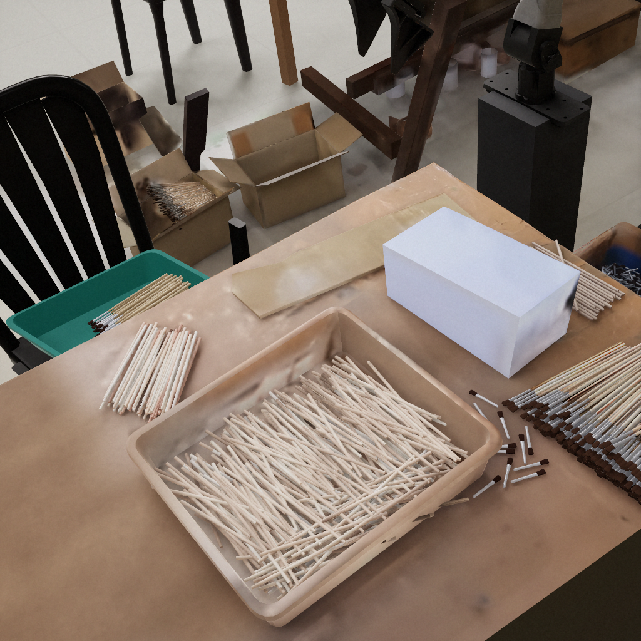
Measured point to point, the empty cardboard box at pixel (305, 161) and the black chair at pixel (52, 164) are 46 in apart.
Along the camera's viewing axis, the stick tray at pixel (375, 446) is 38 in out.
distance from the white box at pixel (499, 277) to the point at (620, 232) is roughly 23 in
Of the black chair at pixel (52, 164) and the empty cardboard box at pixel (305, 161), the one with the larger depth is the empty cardboard box.
The camera sees the point at (561, 295) at a depth of 40 in.
The estimated depth of the white box at pixel (499, 277) from the camera is 41 in.
The depth of the point at (578, 128) is 60 in.
